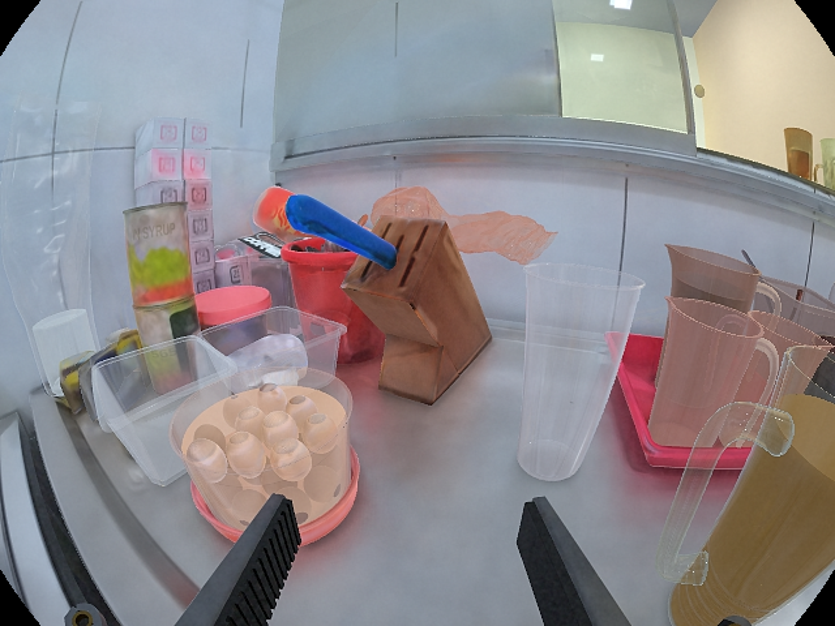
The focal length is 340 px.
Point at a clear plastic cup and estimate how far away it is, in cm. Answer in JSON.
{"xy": [579, 308], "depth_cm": 18.0}
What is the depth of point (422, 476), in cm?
24.6
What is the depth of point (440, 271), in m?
0.307
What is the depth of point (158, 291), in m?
0.291
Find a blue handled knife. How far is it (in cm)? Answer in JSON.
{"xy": [326, 221], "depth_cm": 21.8}
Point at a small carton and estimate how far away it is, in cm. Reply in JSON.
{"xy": [158, 134], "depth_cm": 34.9}
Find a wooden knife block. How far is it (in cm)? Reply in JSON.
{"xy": [440, 298], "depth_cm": 31.7}
